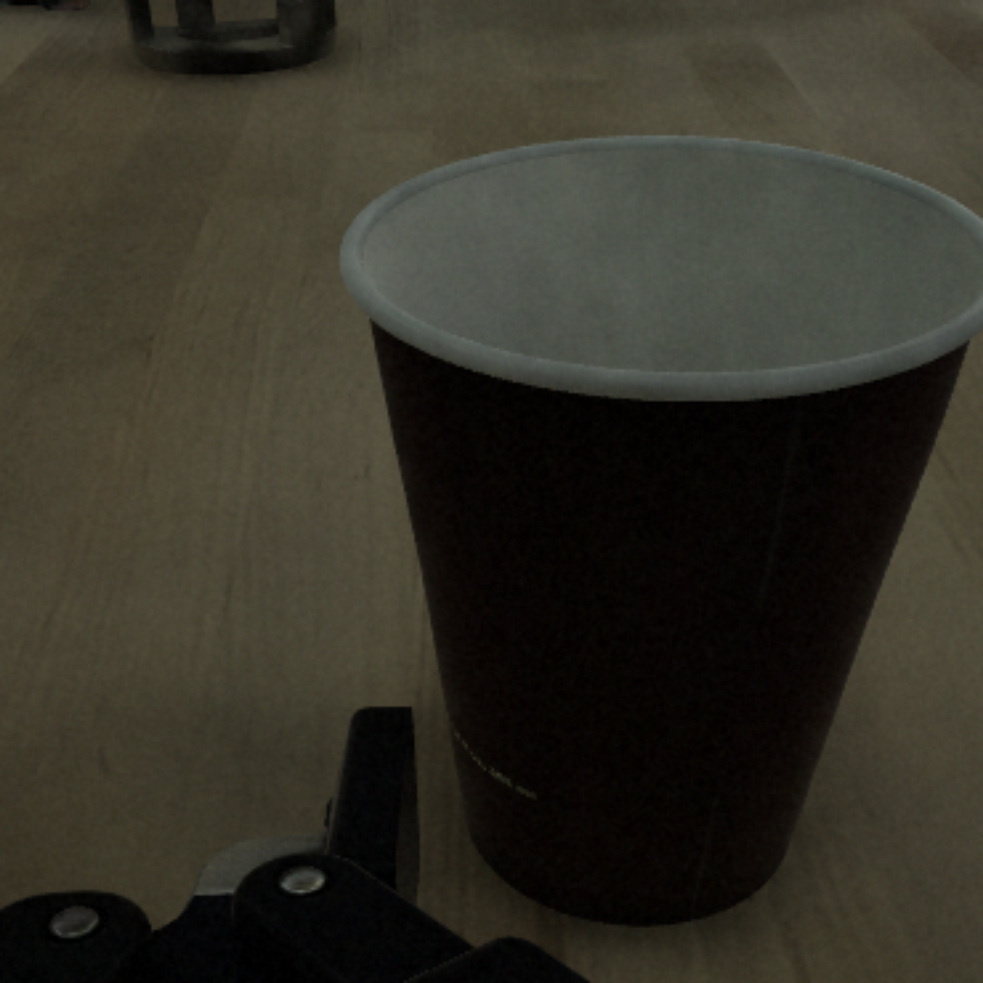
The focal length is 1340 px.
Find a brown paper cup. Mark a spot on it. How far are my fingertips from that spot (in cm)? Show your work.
Where the fingertips would meet: pixel (757, 732), depth ≈ 17.1 cm
Brown paper cup: pixel (705, 474), depth ≈ 16.0 cm
Ahead = object depth − fingertip depth = 16.0 − 17.1 = -1.1 cm
Right of the fingertips ≈ -0.9 cm
Down from the fingertips ≈ -3.2 cm
Distance = √(ahead² + right² + down²) = √((-1.1)² + (-0.9)² + (-3.2)²) = 3.5 cm
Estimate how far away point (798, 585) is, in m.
0.18
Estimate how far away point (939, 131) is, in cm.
57.1
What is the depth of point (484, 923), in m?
0.23
